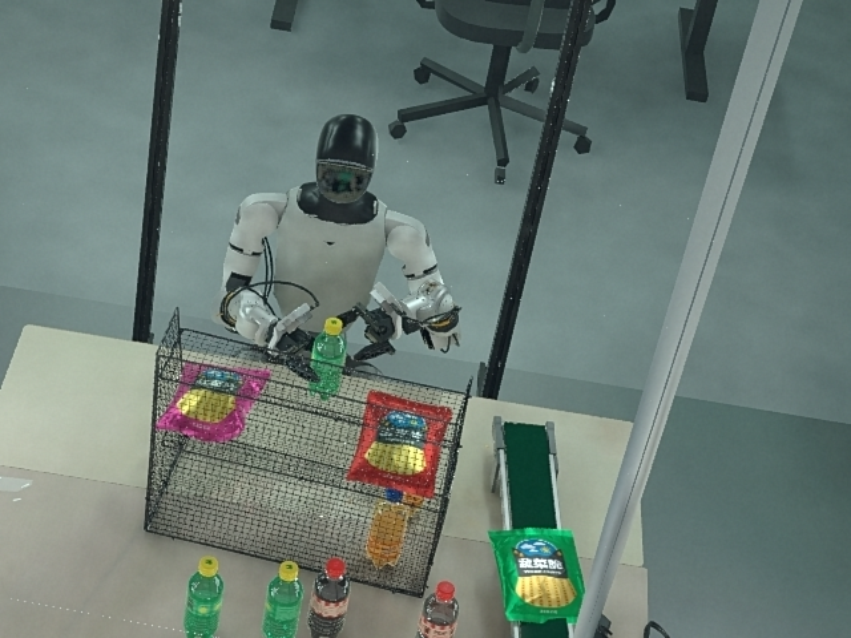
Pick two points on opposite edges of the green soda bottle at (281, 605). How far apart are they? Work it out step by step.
Real size: about 5.7 cm
Opposite edges: (265, 603), (300, 609)
Size in pixels = sqrt((300 - 265)^2 + (609 - 603)^2) = 36 px
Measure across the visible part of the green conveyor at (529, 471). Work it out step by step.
Real size: about 12.3 cm
Opposite edges: (490, 473), (558, 471)
Size in pixels = sqrt((558 - 490)^2 + (473 - 471)^2) = 68 px
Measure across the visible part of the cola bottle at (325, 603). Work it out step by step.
Real size: about 6.1 cm
Opposite edges: (310, 601), (346, 608)
Size in pixels = sqrt((346 - 310)^2 + (608 - 601)^2) = 37 px
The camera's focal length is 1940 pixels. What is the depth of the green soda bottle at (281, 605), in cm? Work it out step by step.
Distance = focal length * real size / size in pixels = 1940 * 5.7 / 36 = 307.2 cm
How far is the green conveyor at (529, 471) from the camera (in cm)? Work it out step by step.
Distance = focal length * real size / size in pixels = 1940 * 12.3 / 68 = 350.9 cm
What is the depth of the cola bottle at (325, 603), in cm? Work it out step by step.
Distance = focal length * real size / size in pixels = 1940 * 6.1 / 37 = 319.8 cm
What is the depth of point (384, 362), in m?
5.074
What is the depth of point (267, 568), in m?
3.313
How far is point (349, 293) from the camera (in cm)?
372.2
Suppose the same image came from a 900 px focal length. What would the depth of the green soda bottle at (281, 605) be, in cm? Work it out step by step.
Distance = focal length * real size / size in pixels = 900 * 5.7 / 36 = 142.5 cm
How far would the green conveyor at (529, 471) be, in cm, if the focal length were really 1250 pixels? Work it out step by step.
Distance = focal length * real size / size in pixels = 1250 * 12.3 / 68 = 226.1 cm
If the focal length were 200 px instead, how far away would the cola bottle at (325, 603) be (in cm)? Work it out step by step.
Distance = focal length * real size / size in pixels = 200 * 6.1 / 37 = 33.0 cm
